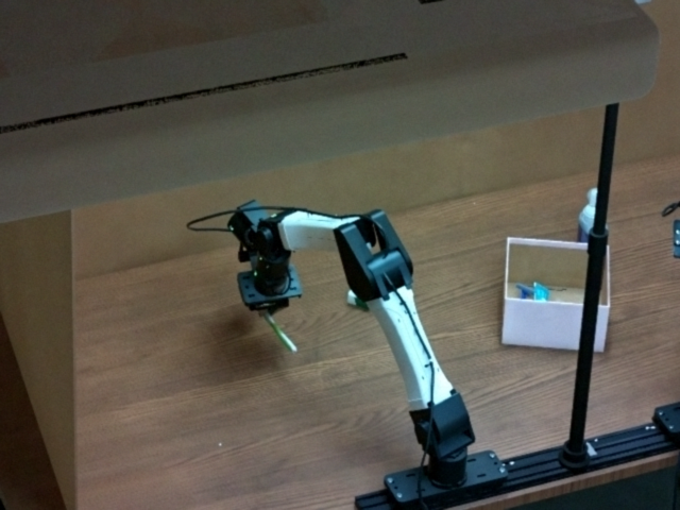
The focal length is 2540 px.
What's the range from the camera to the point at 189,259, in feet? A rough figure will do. 15
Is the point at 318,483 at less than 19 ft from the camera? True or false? true
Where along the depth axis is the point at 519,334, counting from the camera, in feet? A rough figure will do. 15
